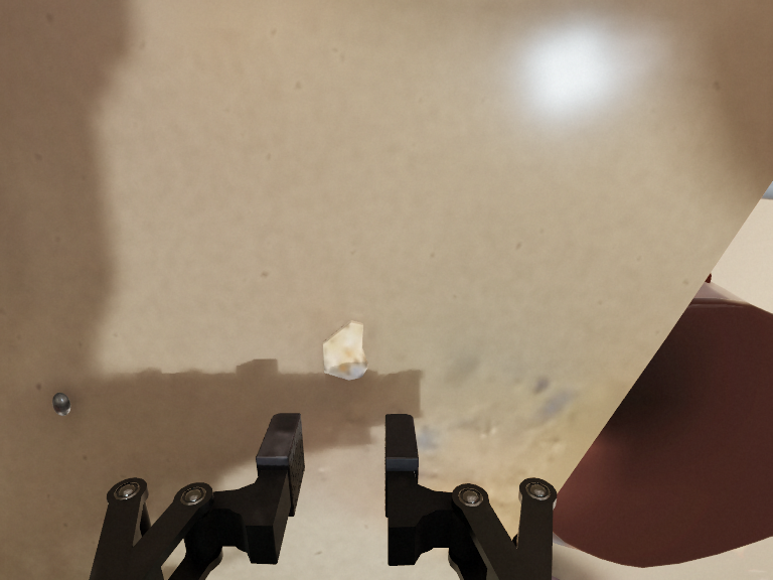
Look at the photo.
Teleop check — nudging the hand 0.017 m forward, would it still be short of the point at [354, 373]?
A. No B. Yes
B. Yes
